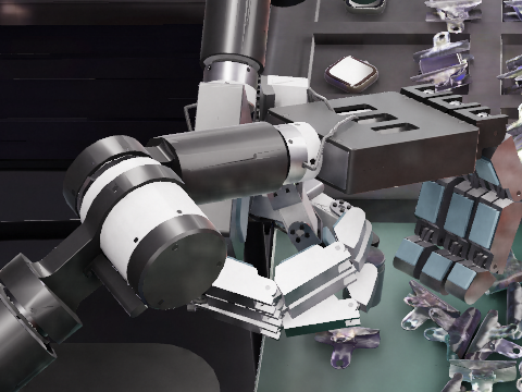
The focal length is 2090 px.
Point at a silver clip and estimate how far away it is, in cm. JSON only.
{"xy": [480, 347], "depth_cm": 168.3}
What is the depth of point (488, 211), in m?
1.567
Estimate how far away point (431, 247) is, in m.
1.617
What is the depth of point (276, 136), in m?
1.439
